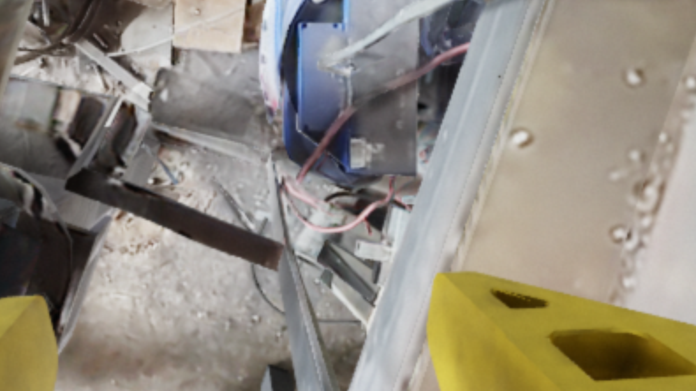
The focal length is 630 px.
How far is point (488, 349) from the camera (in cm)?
7.4
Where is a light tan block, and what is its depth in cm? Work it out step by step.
Pixel: (201, 20)
Endpoints: (174, 11), (242, 17)
Size in pixels = √((242 - 174)² + (17 - 11)²) = 68 px
Actual size ≈ 11.3 cm
Distance from the camera = focal length × actual size / size in pixels = 630 × 11.3 / 68 = 104.7 cm
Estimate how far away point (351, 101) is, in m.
0.682
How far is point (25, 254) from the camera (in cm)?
34.3
